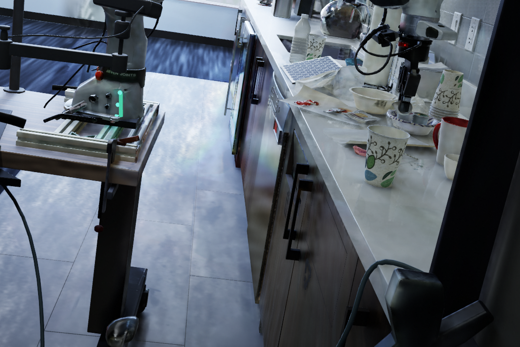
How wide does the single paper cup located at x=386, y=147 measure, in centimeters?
7 cm

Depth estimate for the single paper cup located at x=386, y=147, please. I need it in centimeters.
130 cm

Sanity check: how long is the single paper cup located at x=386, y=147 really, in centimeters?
13 cm

